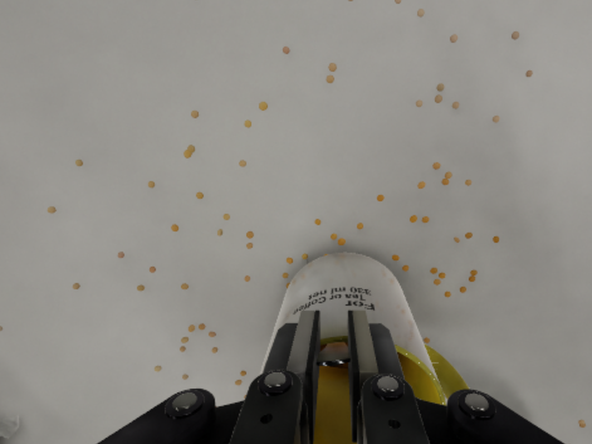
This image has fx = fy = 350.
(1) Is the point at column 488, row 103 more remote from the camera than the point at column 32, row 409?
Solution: no
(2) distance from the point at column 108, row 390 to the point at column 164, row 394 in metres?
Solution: approximately 0.041 m
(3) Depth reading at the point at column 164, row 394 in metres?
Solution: approximately 0.277 m
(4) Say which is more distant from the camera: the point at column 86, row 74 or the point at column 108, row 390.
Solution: the point at column 108, row 390
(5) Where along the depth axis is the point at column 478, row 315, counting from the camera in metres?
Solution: approximately 0.230 m
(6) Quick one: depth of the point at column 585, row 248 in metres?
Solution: approximately 0.208 m
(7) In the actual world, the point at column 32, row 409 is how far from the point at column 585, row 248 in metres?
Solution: approximately 0.412 m
